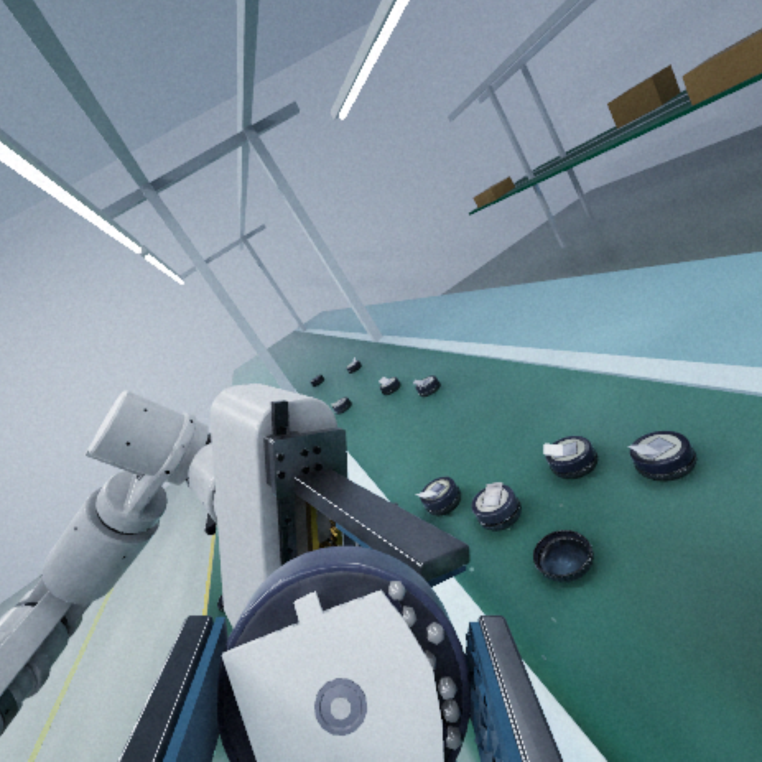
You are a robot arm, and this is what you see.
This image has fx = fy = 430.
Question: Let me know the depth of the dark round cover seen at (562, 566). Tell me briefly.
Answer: The depth is 413 millimeters.

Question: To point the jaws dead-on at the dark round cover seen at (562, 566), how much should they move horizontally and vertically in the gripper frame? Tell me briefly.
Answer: Shift 199 millimeters to the right and 217 millimeters down.

